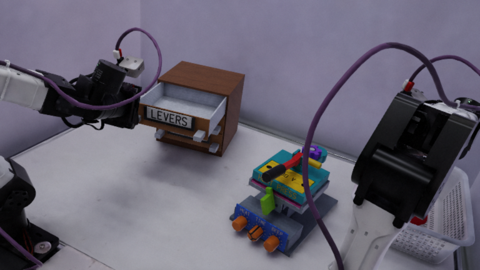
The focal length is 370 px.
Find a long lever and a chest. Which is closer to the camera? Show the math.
Long lever: pixel (274, 170), depth: about 76.7 cm
Chest: pixel (214, 104), depth: about 107.7 cm
Compare the depths: 76.7 < 107.7
Closer: long lever
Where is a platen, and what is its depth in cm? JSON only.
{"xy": [294, 204], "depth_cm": 81.6}
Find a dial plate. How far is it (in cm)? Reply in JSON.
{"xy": [279, 233], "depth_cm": 81.3}
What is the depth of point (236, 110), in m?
1.189
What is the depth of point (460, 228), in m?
0.860
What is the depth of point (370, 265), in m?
0.452
